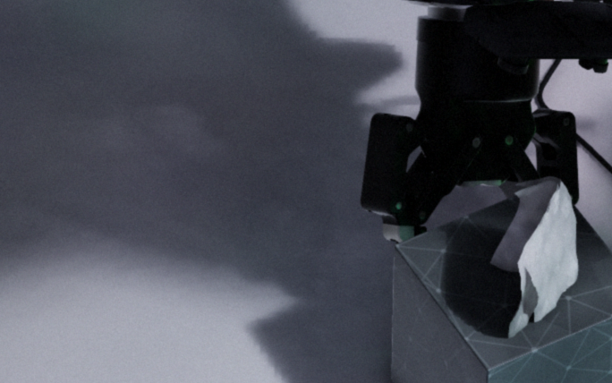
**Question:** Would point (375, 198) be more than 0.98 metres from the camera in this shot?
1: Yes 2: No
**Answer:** 1: Yes

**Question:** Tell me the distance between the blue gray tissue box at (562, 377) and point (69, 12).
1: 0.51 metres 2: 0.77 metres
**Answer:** 1: 0.51 metres

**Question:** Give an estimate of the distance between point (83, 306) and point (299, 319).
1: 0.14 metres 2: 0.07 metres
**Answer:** 1: 0.14 metres

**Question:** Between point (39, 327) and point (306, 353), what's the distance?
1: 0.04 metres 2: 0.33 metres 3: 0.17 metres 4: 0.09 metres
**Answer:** 3: 0.17 metres

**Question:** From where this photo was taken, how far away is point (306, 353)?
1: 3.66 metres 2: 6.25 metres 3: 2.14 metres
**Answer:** 3: 2.14 metres

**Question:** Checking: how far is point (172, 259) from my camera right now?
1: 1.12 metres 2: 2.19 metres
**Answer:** 2: 2.19 metres

